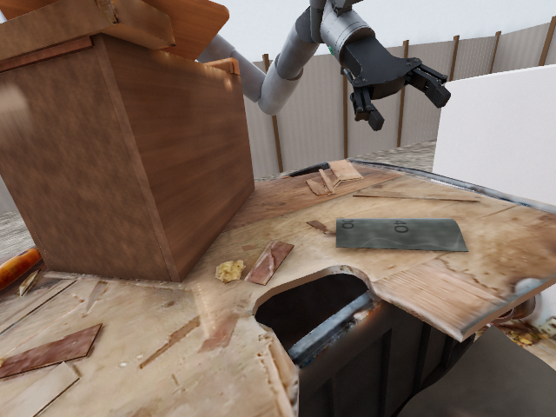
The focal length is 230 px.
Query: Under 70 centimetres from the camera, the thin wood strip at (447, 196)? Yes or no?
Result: Yes.
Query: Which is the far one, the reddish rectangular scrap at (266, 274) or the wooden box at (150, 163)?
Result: The reddish rectangular scrap.
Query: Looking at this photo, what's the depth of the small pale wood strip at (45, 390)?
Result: 14.5 centimetres.
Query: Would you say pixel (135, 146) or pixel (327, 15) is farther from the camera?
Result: Pixel (327, 15).
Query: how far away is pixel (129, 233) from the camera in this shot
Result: 21.3 centimetres.
